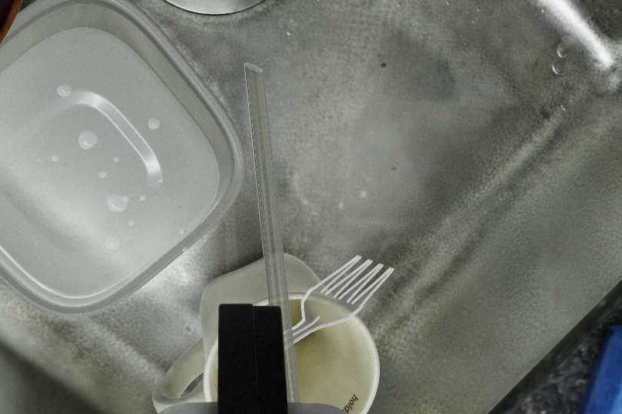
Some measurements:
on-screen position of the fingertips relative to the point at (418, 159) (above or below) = Below.
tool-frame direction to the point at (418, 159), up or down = Down.
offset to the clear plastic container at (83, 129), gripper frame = Left: 0.08 m, down: 0.07 m and forward: 0.26 m.
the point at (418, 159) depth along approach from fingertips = 0.33 m.
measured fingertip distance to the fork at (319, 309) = 0.24 m.
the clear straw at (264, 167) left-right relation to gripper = Right.
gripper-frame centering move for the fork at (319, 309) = Right: 0.04 m and down: 0.14 m.
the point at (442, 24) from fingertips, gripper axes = Right: 0.12 m, down: 0.04 m and forward: 0.35 m.
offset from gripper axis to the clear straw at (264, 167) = Right: 0.01 m and down: 0.08 m.
